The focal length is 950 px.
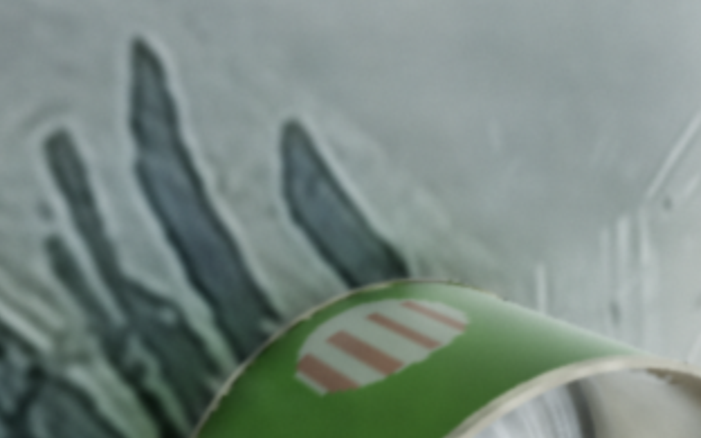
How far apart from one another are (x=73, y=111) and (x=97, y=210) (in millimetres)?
17

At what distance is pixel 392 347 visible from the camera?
15.6cm

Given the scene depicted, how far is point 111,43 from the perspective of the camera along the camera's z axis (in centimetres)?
15.4

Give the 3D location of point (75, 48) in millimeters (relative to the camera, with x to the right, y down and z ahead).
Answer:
(-45, -28, 151)

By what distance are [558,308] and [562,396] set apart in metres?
0.02

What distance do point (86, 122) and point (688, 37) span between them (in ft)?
0.44

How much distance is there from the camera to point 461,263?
0.19 m

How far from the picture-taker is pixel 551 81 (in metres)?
0.20

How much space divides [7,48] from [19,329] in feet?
0.15

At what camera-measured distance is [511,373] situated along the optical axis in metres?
0.14

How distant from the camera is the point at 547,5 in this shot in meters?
0.20

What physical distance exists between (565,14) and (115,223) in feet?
0.33

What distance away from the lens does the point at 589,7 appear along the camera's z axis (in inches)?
7.91

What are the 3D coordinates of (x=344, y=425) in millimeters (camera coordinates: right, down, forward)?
(-1, 31, 144)

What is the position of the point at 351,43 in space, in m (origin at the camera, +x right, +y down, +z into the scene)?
(0.000, -0.032, 0.175)

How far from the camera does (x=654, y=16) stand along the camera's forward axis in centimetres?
21.0

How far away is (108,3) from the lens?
15.3 centimetres

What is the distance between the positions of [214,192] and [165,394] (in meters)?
0.04
